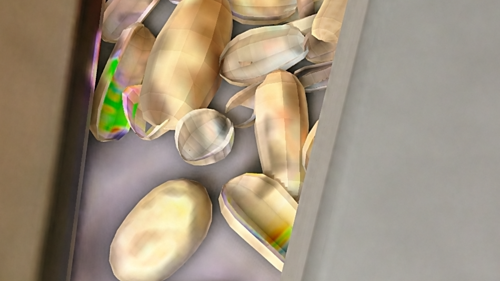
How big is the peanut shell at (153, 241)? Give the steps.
Real size ≈ 3.3 cm
Opposite edges: (120, 280), (202, 185)
Size in the image = √((202 - 120)² + (280 - 185)²) = 125 px
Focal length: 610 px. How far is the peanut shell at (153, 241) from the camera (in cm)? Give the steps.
Depth = focal length · real size / size in the image = 610 · 3.3 / 125 = 16.1 cm
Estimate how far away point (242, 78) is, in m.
0.186
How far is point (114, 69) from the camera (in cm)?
18.1
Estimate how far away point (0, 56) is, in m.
0.154
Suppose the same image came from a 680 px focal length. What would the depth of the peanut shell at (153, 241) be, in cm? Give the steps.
Depth = focal length · real size / size in the image = 680 · 3.3 / 125 = 18.0 cm
